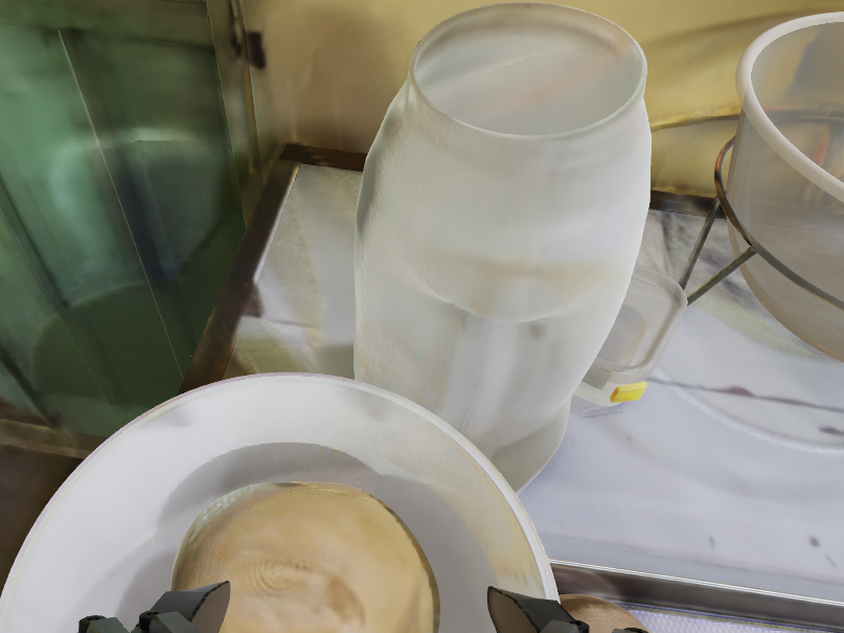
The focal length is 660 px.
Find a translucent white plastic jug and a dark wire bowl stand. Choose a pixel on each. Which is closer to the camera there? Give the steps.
Translucent white plastic jug: at (521, 151), depth ~ 25.8 cm
Dark wire bowl stand: at (725, 205), depth ~ 50.6 cm
Compare the depths: 25.8 < 50.6
Closer: translucent white plastic jug
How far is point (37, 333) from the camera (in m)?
1.230
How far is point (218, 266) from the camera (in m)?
0.984
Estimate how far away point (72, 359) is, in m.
1.285
